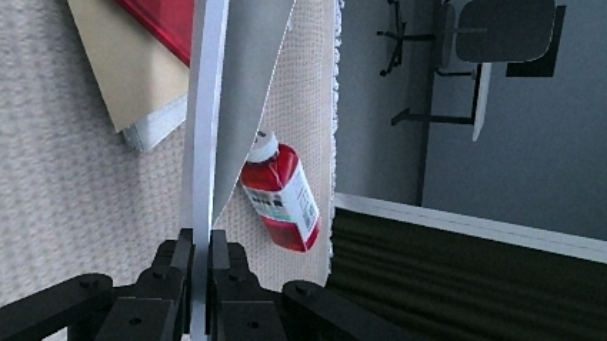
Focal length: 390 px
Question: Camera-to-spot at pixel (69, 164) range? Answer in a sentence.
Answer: The camera is 25.2cm from the spot at pixel (69, 164).

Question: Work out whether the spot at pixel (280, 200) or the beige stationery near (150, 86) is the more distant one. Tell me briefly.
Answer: Farther: the spot at pixel (280, 200)

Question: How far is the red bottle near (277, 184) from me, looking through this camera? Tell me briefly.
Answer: 42.7cm, roughly.

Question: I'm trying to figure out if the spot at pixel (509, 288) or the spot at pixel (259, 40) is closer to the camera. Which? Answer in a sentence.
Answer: The spot at pixel (259, 40) is nearer.

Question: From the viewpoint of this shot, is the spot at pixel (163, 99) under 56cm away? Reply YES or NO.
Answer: YES.

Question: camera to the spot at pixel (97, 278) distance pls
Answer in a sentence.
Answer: The camera is 9.4cm from the spot at pixel (97, 278).

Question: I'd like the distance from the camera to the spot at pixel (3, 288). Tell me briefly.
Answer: Estimated at 22.2cm.

